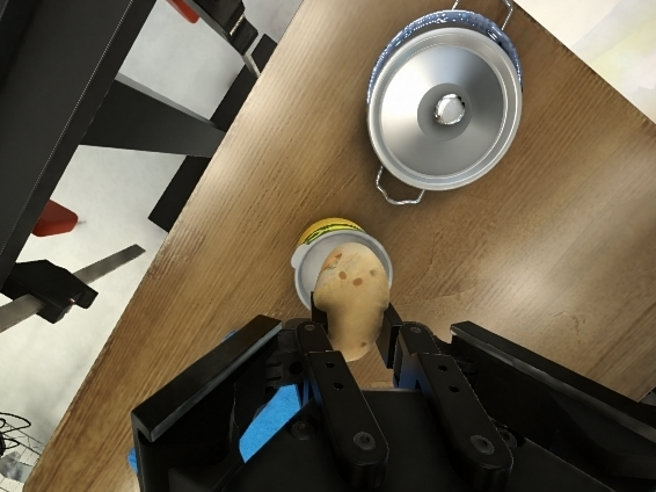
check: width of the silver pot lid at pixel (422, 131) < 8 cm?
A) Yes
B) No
B

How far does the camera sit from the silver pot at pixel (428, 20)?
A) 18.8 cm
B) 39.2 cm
A

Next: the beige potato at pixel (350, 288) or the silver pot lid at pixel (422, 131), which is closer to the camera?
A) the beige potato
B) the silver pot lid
A

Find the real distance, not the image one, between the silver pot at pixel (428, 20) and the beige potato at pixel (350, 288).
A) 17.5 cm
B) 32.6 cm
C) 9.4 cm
A

